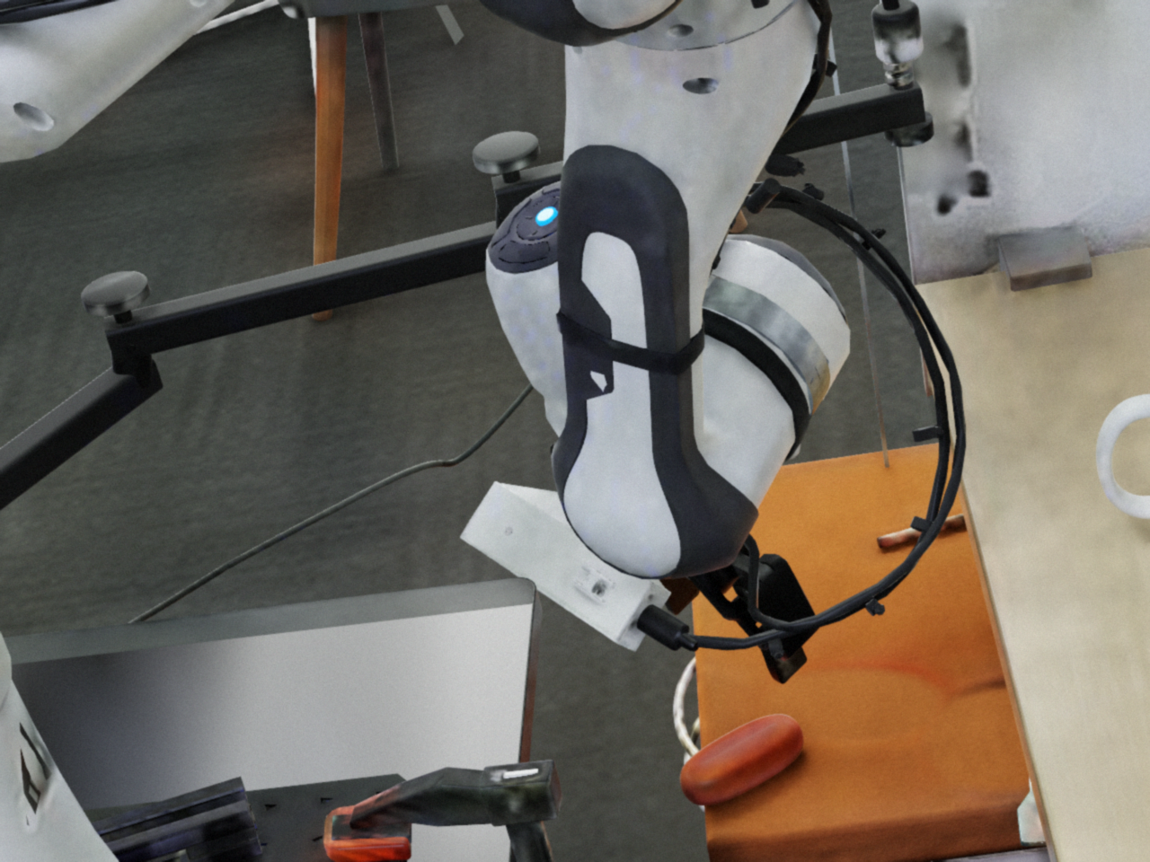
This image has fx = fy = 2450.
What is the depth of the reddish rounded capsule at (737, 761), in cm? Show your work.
Physical span ≈ 8.5 cm
Opposite edges: (683, 792), (800, 726)
Span in pixels = sqrt((800 - 683)^2 + (792 - 726)^2) = 134 px
Distance from the camera = focal length * physical span / span in pixels = 2450 * 8.5 / 134 = 155.4 cm
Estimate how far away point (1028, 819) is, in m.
1.429
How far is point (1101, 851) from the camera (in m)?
1.093
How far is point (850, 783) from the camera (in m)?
1.486
